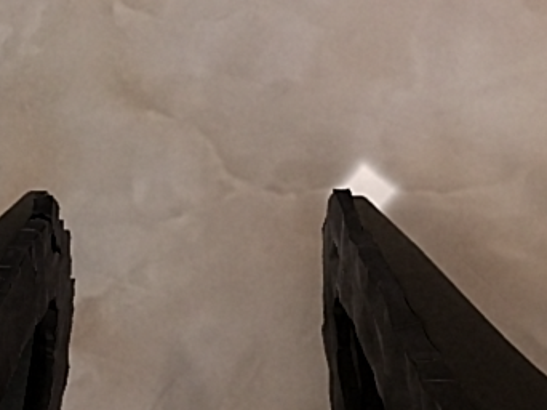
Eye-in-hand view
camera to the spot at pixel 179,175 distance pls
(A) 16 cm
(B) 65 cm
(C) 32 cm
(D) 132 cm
(A)
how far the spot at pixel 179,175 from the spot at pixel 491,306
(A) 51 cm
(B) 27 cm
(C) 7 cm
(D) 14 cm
(C)
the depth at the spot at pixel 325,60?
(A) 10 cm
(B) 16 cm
(B)
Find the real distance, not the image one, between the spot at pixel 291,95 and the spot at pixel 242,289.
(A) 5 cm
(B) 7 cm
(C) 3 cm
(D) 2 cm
(A)
